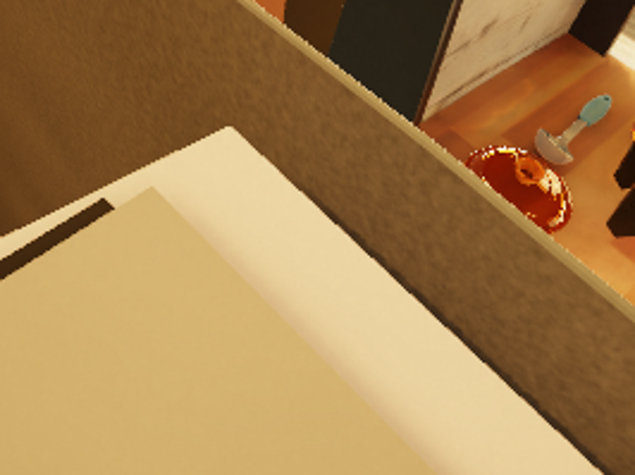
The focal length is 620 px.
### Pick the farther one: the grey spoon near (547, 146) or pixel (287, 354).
The grey spoon near (547, 146)

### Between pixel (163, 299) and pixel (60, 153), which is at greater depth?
Pixel (60, 153)

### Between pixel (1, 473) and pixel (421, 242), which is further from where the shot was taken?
Pixel (421, 242)

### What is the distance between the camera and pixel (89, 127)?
Roughly 16.2 in

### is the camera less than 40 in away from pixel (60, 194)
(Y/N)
Y

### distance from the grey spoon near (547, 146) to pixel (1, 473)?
Roughly 17.1 in

